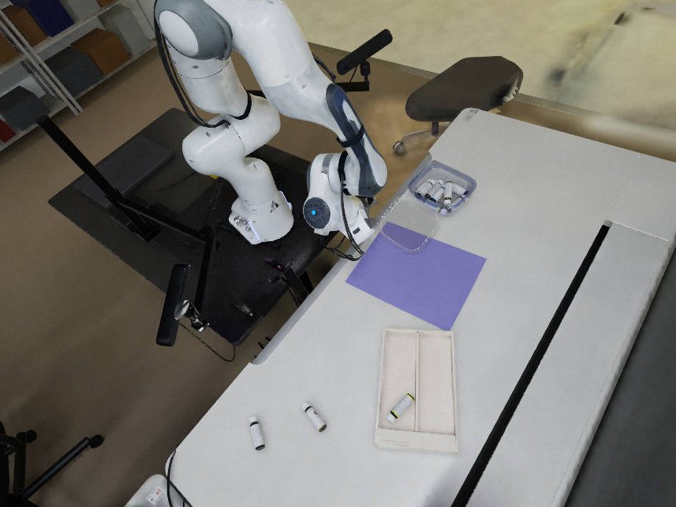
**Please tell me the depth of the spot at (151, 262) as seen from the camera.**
1262 millimetres

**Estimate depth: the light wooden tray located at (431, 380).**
927 millimetres

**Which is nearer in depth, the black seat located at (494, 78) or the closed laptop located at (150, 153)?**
the closed laptop

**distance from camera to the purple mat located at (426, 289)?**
1074 millimetres

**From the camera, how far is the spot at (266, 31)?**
611 millimetres

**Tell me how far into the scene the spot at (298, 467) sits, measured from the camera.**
861 millimetres

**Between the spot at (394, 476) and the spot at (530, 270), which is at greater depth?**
the spot at (530, 270)

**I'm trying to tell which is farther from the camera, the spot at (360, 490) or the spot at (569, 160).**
the spot at (569, 160)

